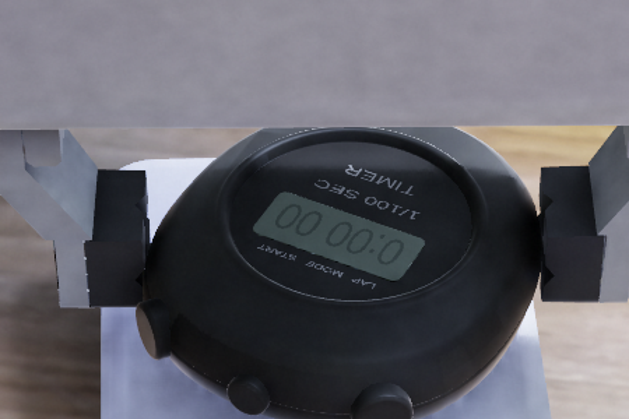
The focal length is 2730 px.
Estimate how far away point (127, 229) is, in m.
0.446
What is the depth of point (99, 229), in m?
0.446
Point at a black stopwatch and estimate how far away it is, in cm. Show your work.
Position in the image: (401, 264)
Edges: (155, 231), (529, 306)
Size in pixels = √((529 − 155)² + (306 − 231)²) = 381 px
Real size ≈ 6.3 cm
Depth = focal length × real size / size in pixels = 2730 × 6.3 / 381 = 45.1 cm
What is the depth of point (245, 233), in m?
0.449
